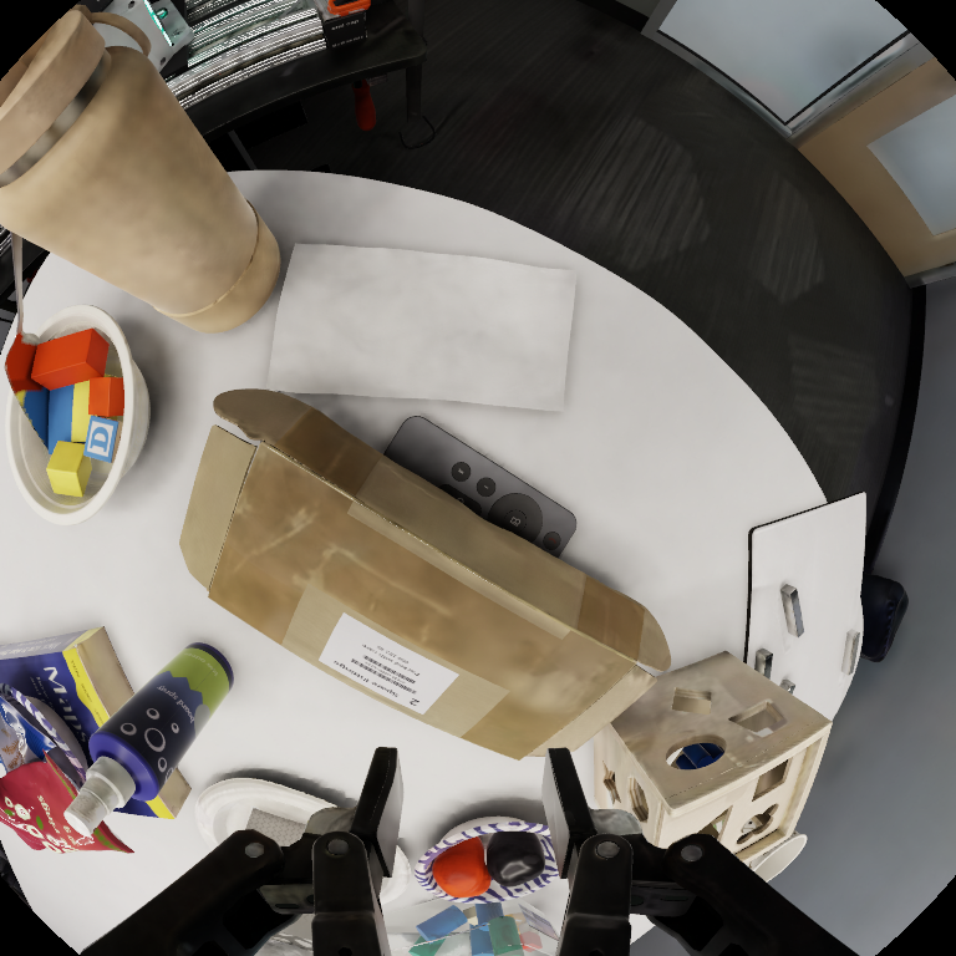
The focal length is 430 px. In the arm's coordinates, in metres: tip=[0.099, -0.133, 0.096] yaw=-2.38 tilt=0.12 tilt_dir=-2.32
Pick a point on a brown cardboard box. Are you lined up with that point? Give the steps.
Brown cardboard box: pixel (494, 669)
Spot straight below the gripper: (450, 628)
Offset right in the picture ≈ 0.025 m
Offset up in the picture ≈ -0.029 m
Picture right, in the arm's axes = (cos(yaw), sin(yaw)) = (cos(-2.38), sin(-2.38)) = (-0.724, -0.690)
Picture up, in the arm's axes = (-sin(yaw), cos(yaw)) = (0.690, -0.724)
Move = offset right · picture right + offset up · picture up = 0.025 · (-0.724, -0.690) + (-0.029) · (0.690, -0.724) = (-0.038, 0.004) m
Target = tip + move = (0.099, -0.133) + (-0.038, 0.004) = (0.061, -0.129) m
Distance to move = √((-0.038)² + 0.004²) = 0.038 m
Lined up (within 0.02 m)? 0.038 ≥ 0.02, so no
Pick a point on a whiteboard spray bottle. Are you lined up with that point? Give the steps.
Whiteboard spray bottle: pixel (191, 676)
Spot straight below the gripper: (450, 628)
Offset right in the picture ≈ -0.183 m
Offset up in the picture ≈ -0.057 m
Picture right, in the arm's axes = (cos(yaw), sin(yaw)) = (cos(-2.38), sin(-2.38)) = (-0.724, -0.690)
Picture up, in the arm's axes = (-sin(yaw), cos(yaw)) = (0.690, -0.724)
Move = offset right · picture right + offset up · picture up = -0.183 · (-0.724, -0.690) + (-0.057) · (0.690, -0.724) = (0.093, 0.168) m
Target = tip + move = (0.099, -0.133) + (0.093, 0.168) = (0.192, 0.035) m
Distance to move = √(0.093² + 0.168²) = 0.192 m
Lined up (within 0.02 m)? 0.192 ≥ 0.02, so no
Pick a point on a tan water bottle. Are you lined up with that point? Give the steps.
Tan water bottle: pixel (177, 234)
Spot straight below the gripper: (450, 628)
Offset right in the picture ≈ -0.134 m
Offset up in the picture ≈ 0.201 m
Picture right, in the arm's axes = (cos(yaw), sin(yaw)) = (cos(-2.38), sin(-2.38)) = (-0.724, -0.690)
Picture up, in the arm's axes = (-sin(yaw), cos(yaw)) = (0.690, -0.724)
Move = offset right · picture right + offset up · picture up = -0.134 · (-0.724, -0.690) + 0.201 · (0.690, -0.724) = (0.236, -0.053) m
Target = tip + move = (0.099, -0.133) + (0.236, -0.053) = (0.335, -0.186) m
Distance to move = √(0.236² + (-0.053)²) = 0.242 m
Lined up (within 0.02 m)? 0.242 ≥ 0.02, so no
